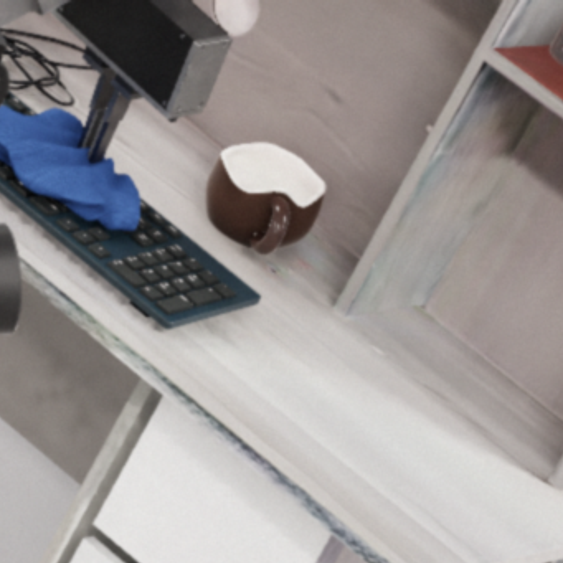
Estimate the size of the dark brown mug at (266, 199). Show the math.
True size: about 10.2 cm
Opposite edges: (211, 170), (313, 224)
Apparent size = sqrt((313 - 211)^2 + (224 - 170)^2) = 115 px
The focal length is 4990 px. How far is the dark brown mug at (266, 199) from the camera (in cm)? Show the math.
Distance from the camera = focal length * true size / apparent size = 4990 * 10.2 / 115 = 442.6 cm
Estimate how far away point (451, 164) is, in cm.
433.2
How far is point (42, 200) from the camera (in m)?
4.22
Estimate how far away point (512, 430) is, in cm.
431.6
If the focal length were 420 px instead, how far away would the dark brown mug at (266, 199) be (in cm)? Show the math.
Distance from the camera = focal length * true size / apparent size = 420 * 10.2 / 115 = 37.3 cm
